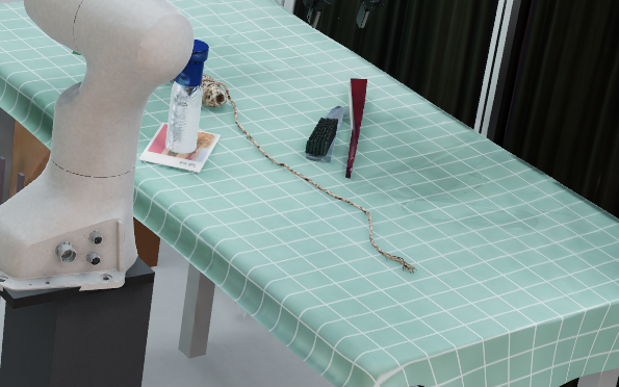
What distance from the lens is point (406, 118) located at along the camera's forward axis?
10.515 feet

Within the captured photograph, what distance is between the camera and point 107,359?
2.656 meters

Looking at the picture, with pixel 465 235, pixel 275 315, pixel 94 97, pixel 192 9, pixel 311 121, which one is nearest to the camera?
pixel 94 97

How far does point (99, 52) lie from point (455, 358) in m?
0.602

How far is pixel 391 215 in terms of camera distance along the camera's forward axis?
288.7 cm

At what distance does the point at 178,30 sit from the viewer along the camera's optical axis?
241.8 cm

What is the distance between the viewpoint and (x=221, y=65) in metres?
3.297

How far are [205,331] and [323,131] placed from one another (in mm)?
901

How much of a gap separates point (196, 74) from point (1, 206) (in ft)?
1.465

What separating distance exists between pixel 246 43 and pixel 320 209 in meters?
0.604

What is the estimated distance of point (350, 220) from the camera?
2857 mm

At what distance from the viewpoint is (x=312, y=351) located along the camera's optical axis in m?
2.588

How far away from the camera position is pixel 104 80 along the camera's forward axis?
245.4cm

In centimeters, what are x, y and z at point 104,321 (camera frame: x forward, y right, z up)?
(262.4, -26.7, -16.7)

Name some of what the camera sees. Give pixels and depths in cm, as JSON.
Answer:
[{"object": "brush", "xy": [326, 130], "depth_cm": 304.4}, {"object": "long dark red bar", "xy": [358, 96], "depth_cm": 319.3}]

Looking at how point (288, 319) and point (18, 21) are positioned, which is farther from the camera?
point (18, 21)

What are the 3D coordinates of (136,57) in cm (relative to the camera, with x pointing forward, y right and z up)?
(240.6, -20.6, 16.2)

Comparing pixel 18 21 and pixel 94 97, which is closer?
pixel 94 97
